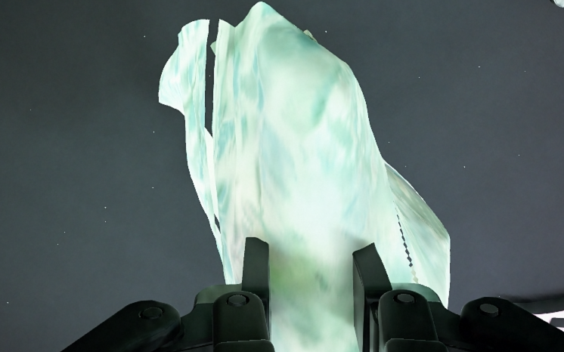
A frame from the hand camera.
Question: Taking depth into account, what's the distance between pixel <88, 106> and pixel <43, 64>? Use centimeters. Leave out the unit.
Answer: 3.5

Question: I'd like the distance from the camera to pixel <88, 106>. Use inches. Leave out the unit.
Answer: 13.6

